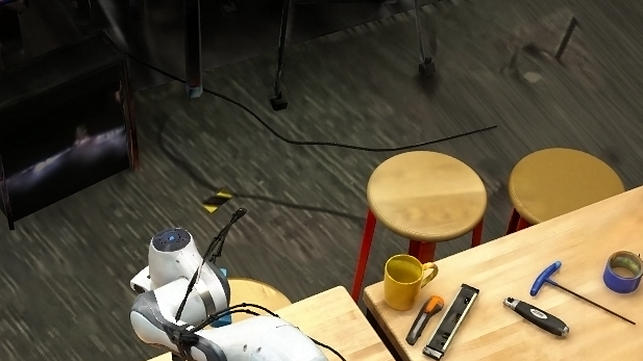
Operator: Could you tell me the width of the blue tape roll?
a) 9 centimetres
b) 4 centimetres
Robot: a) 9 centimetres
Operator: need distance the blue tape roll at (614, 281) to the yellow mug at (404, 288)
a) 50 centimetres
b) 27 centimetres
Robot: a) 50 centimetres
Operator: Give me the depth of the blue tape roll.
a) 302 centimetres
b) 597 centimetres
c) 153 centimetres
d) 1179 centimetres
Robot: a) 302 centimetres
